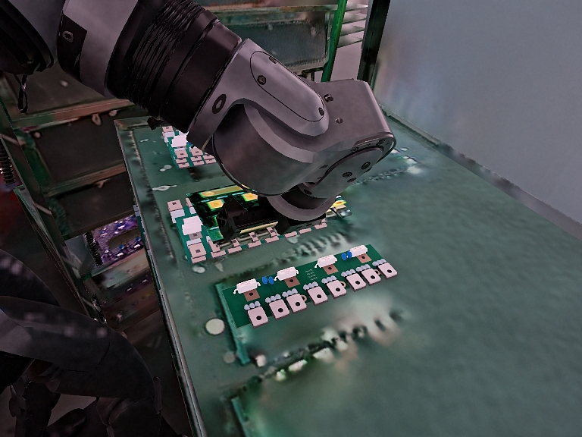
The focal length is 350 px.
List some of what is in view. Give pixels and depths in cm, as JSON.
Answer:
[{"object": "green circuit board", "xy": [279, 299], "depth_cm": 34.1}]

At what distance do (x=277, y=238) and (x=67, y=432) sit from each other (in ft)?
3.013

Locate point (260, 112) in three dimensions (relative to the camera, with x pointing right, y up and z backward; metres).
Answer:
(-0.014, 0.049, -0.161)

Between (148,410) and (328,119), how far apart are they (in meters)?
0.715

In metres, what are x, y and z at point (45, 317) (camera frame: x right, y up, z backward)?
(-0.323, -0.130, -0.459)

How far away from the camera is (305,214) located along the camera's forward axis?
0.272m

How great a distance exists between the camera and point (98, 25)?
0.443 ft

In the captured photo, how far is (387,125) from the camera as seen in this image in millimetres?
205

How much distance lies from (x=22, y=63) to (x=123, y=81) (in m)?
0.045

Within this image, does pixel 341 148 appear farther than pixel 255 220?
No

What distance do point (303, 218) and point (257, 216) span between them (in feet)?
0.132

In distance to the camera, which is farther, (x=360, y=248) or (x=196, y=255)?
(x=360, y=248)

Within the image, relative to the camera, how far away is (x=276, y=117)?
6.33 inches

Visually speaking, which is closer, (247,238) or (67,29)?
(67,29)

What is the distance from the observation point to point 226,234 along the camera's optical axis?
0.334m

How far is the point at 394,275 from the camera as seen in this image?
37.8cm

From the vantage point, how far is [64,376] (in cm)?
48.3

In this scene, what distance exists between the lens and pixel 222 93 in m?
0.153
